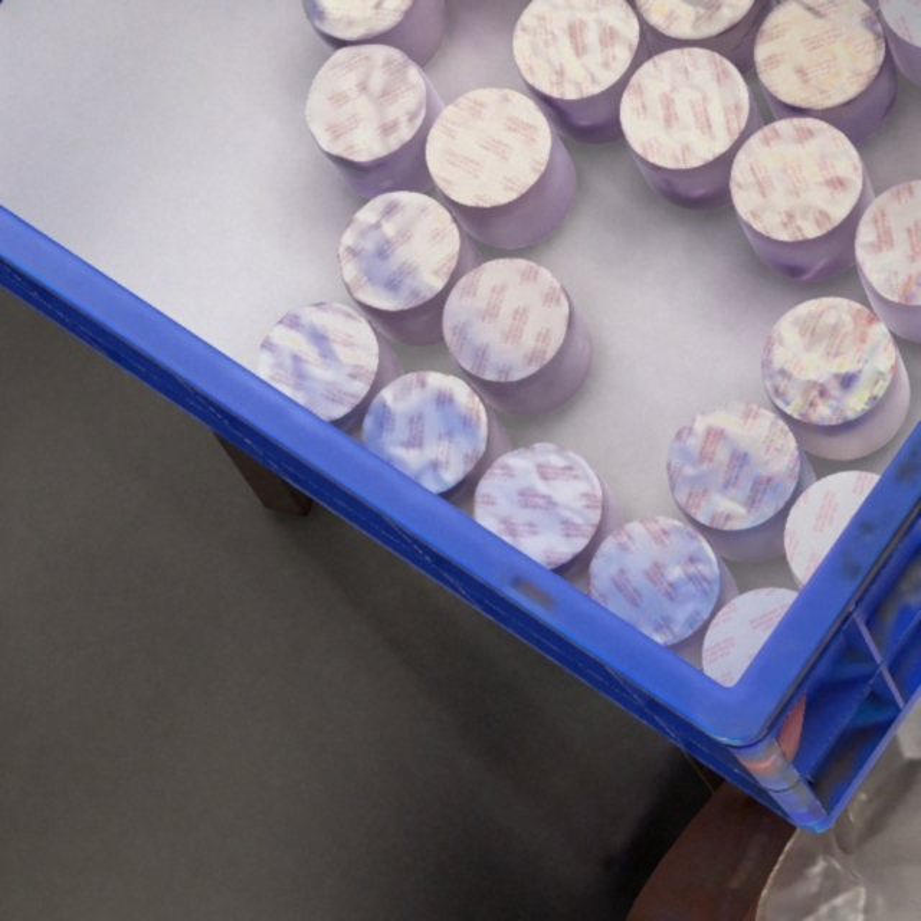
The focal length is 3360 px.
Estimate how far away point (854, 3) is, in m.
1.592
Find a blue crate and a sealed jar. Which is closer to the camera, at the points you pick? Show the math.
Blue crate: at (846, 701), depth ≈ 145.2 cm
Sealed jar: at (490, 137), depth ≈ 161.3 cm
Comparison: 145.2 < 161.3
Closer: blue crate
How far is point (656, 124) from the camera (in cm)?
159.4
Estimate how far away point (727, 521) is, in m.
1.531
